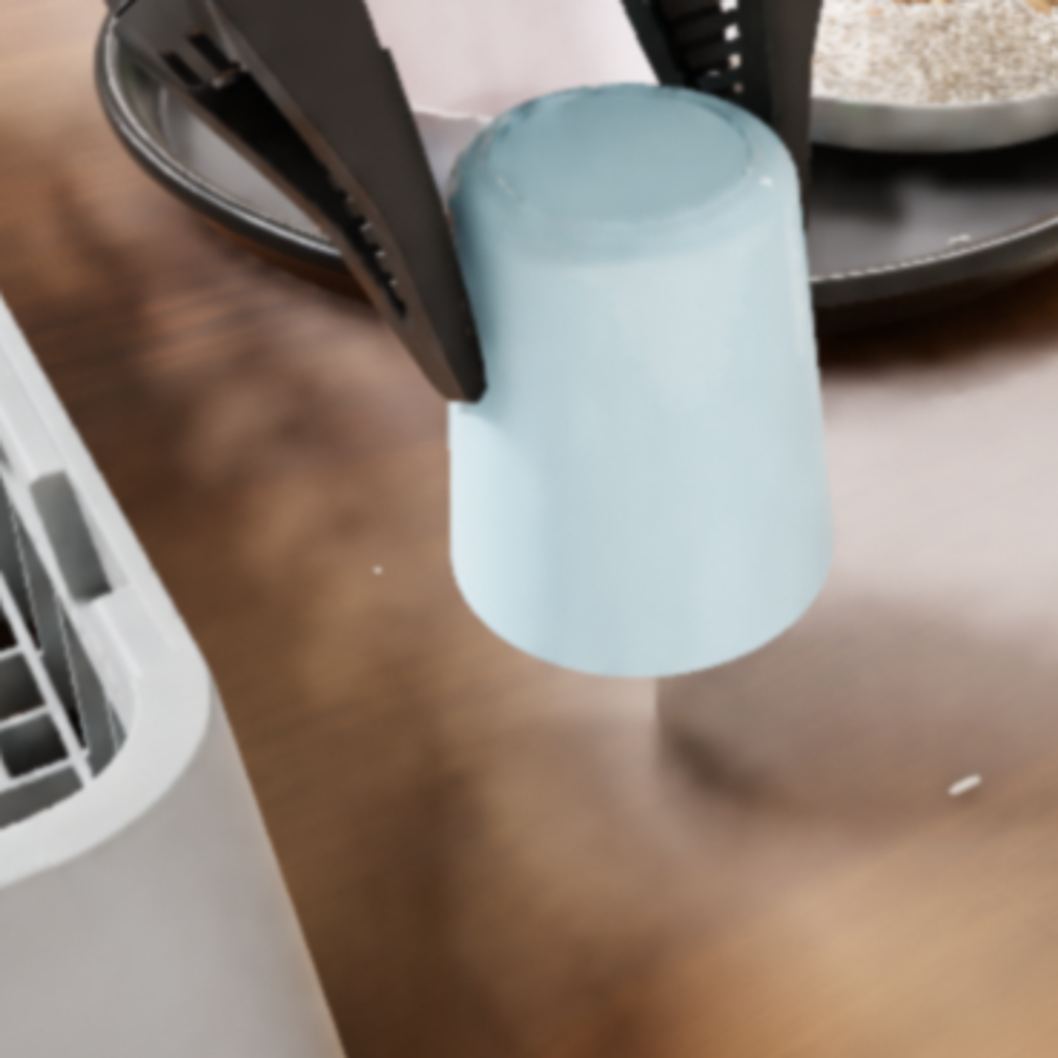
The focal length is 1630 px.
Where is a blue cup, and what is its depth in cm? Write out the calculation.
Location: (695, 348)
Edges: (638, 83), (643, 676)
Size in pixels = √((643 - 638)² + (676 - 83)²) = 593 px
Actual size ≈ 10.2 cm
Depth = focal length × actual size / size in pixels = 1630 × 10.2 / 593 = 28.0 cm
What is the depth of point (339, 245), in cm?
27.4
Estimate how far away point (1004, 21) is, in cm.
55.6
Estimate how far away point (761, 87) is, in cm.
27.5
